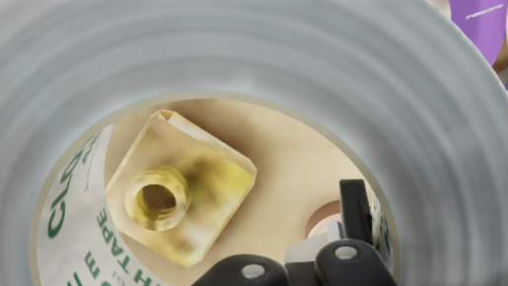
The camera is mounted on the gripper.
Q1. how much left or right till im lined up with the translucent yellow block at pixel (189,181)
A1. From here, 0.080 m left.

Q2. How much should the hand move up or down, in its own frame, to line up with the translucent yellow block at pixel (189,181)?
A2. Move 0.027 m down.

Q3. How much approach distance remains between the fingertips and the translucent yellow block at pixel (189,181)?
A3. 0.091 m along the approach axis.

